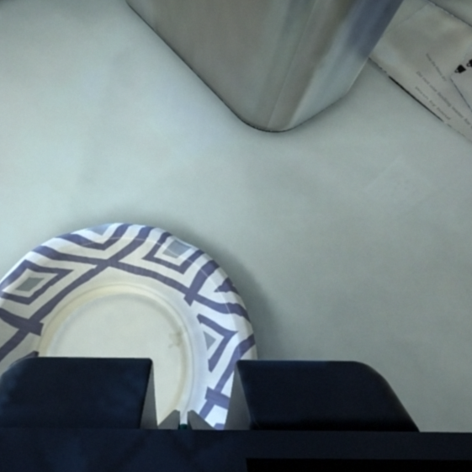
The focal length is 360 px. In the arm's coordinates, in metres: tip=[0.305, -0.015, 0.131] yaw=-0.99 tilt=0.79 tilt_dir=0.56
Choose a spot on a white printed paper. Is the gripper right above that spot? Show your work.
White printed paper: at (437, 52)
Going straight down, the gripper lands at: (178, 407)
Offset right in the picture: about 0.239 m
Offset up in the picture: about 0.291 m
Picture right, in the arm's axes = (cos(yaw), sin(yaw)) = (cos(-0.99), sin(-0.99)) = (0.549, -0.836)
Picture up, in the arm's axes = (-sin(yaw), cos(yaw)) = (0.836, 0.549)
Move = offset right * picture right + offset up * picture up = 0.239 * (0.549, -0.836) + 0.291 * (0.836, 0.549) = (0.374, -0.040) m
Target = tip + move = (0.305, -0.015) + (0.374, -0.040) = (0.679, -0.055) m
Length of the move = sqrt(0.374^2 + (-0.040)^2) = 0.376 m
Lined up (within 0.02 m)? 0.376 >= 0.02, so no
